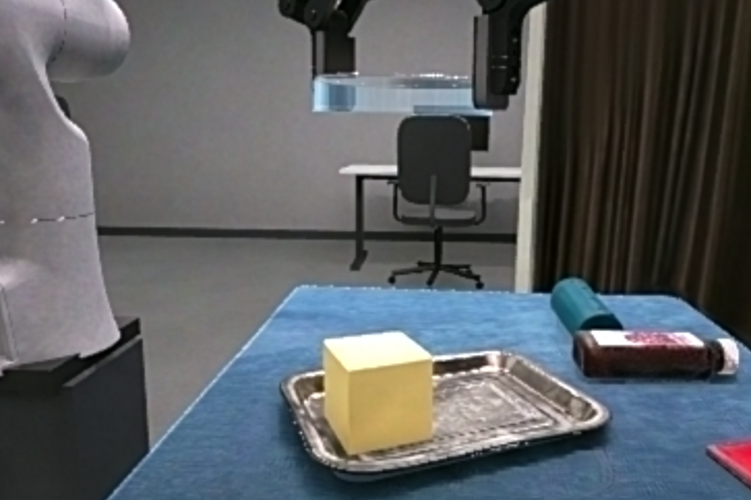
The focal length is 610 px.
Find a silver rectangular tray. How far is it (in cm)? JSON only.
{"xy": [524, 405], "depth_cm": 55.1}
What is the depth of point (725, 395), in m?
0.587
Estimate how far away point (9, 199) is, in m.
0.572
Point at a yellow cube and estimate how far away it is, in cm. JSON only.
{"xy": [398, 389], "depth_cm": 46.7}
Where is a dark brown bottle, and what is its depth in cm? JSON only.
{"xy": [642, 352], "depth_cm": 60.9}
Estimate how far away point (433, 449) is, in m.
0.472
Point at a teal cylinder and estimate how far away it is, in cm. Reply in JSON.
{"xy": [596, 317], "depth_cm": 69.7}
